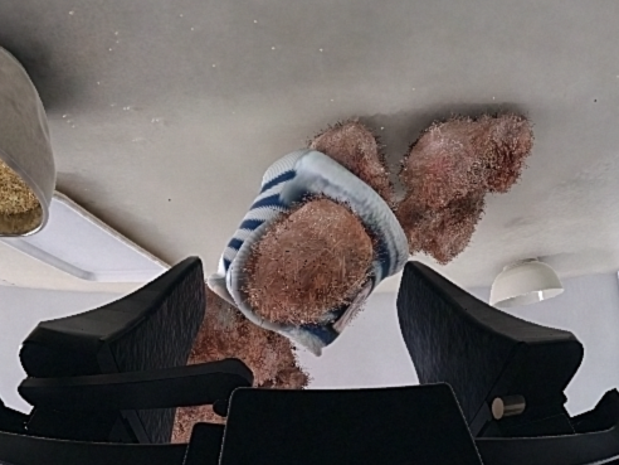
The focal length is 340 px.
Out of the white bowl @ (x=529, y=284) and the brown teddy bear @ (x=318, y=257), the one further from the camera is the white bowl.
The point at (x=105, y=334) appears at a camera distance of five centimetres.
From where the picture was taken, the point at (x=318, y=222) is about ten centimetres away.
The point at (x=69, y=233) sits thirty-one centimetres from the camera.
